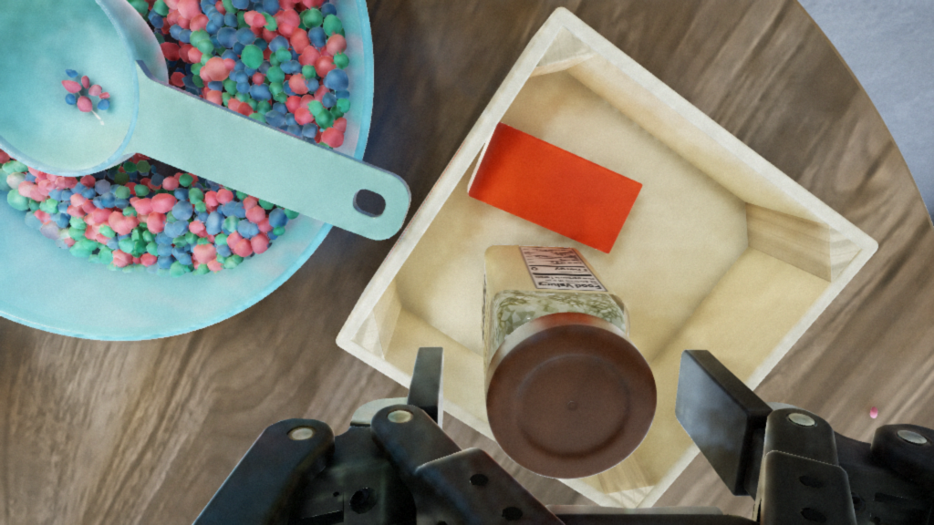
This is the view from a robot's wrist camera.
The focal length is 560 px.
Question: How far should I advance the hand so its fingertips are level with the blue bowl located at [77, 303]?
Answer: The forward distance from the fingertips along the gripper's pointing direction to the blue bowl located at [77, 303] is 3.3 cm.

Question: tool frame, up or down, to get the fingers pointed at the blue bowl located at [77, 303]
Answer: For pointing at the blue bowl located at [77, 303], the required vertical shift in the gripper frame is up.

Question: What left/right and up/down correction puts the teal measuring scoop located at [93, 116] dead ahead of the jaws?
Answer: To center the teal measuring scoop on the tool axis, the gripper moves 15.6 cm left and 7.3 cm up.

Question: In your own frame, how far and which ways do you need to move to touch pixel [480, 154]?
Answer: To bring the fingertips to pixel [480, 154], the gripper must move 2.0 cm left, 5.8 cm up and 8.4 cm forward.

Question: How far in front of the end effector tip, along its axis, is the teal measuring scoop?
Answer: The approach-axis offset between the TCP and the teal measuring scoop is 5.1 cm.

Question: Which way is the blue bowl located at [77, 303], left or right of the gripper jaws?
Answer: With respect to the fingers, the blue bowl located at [77, 303] is located on the left.

